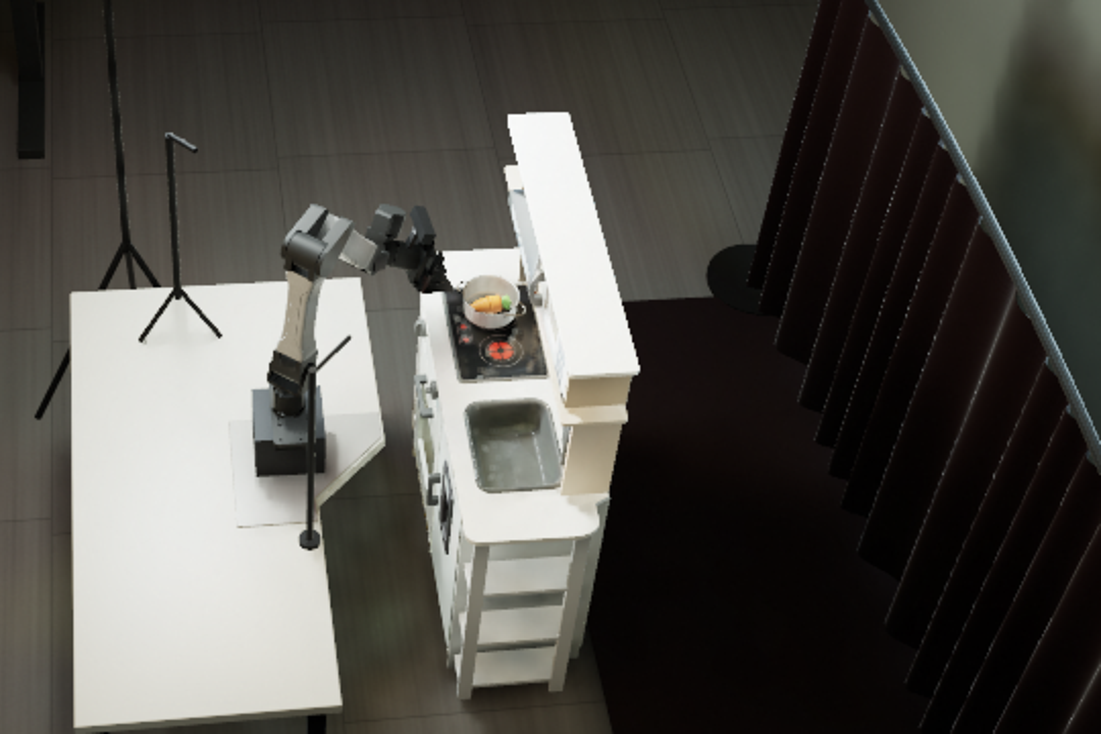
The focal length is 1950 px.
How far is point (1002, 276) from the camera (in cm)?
370.8
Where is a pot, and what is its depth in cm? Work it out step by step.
Location: (502, 284)
Edge pixels: (465, 309), (519, 291)
Apparent size = sqrt((519 - 465)^2 + (309 - 291)^2) = 57 px
True size: about 12.6 cm
Distance from the camera = focal length * true size / apparent size = 1950 * 12.6 / 57 = 431.1 cm
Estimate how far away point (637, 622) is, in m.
4.278
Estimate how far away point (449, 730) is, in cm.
406.6
